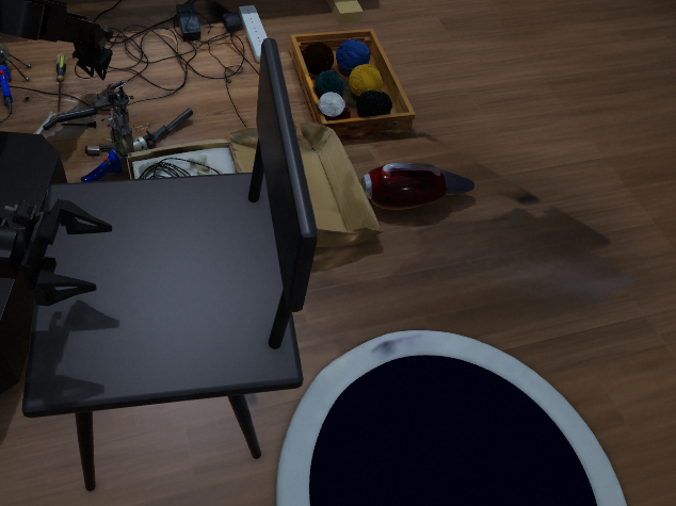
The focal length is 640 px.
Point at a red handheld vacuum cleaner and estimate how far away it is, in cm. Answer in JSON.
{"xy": [419, 190], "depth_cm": 175.3}
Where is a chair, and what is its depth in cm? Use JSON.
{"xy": [239, 246], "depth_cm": 116.4}
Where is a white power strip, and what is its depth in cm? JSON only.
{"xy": [248, 17], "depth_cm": 233.5}
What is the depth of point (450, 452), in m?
1.394
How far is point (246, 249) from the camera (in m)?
1.161
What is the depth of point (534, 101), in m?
2.198
